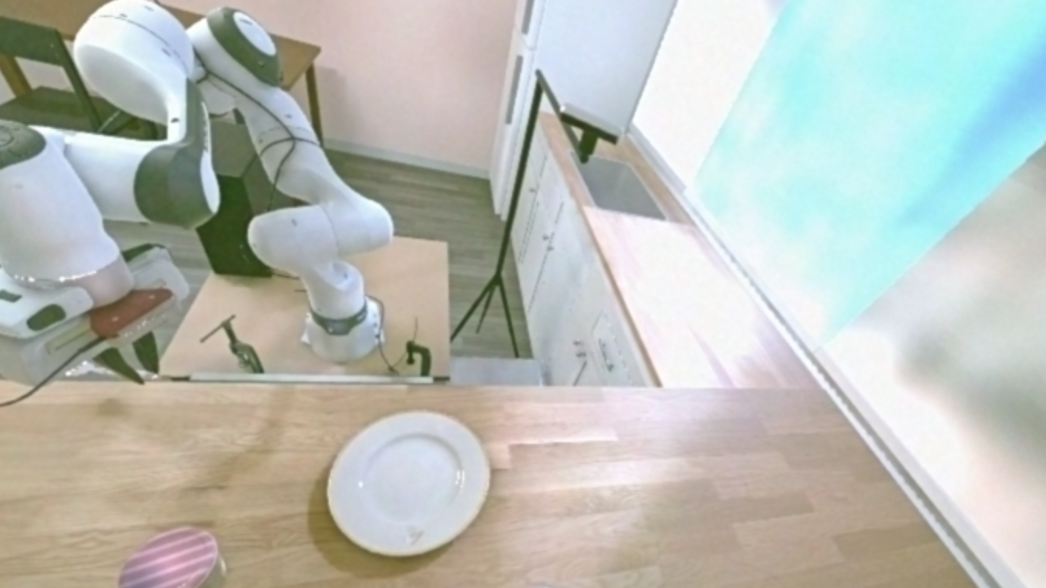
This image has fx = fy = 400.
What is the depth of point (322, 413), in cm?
73.7
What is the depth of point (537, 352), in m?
2.10
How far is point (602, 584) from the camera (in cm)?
67.4
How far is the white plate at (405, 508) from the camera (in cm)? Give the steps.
Actual size ~ 25.1 cm
Edges: (408, 411), (408, 555)
Size in pixels = 555 - 411 = 144 px
Distance = focal length * actual size / size in pixels = 400 * 25.1 / 144 = 69.7 cm
